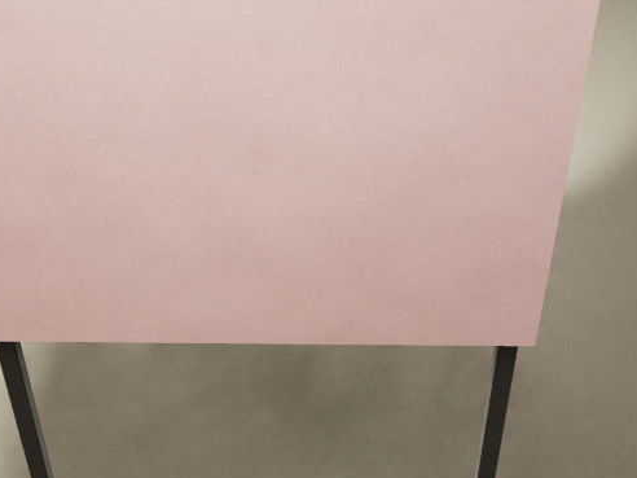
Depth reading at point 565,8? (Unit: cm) Roughly 155 cm.
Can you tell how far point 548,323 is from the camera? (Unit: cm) Roughly 291 cm.
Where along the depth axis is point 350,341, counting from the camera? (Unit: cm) Roughly 199 cm.
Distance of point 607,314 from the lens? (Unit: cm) Roughly 293 cm.
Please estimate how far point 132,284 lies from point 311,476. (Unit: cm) Roughly 88 cm.
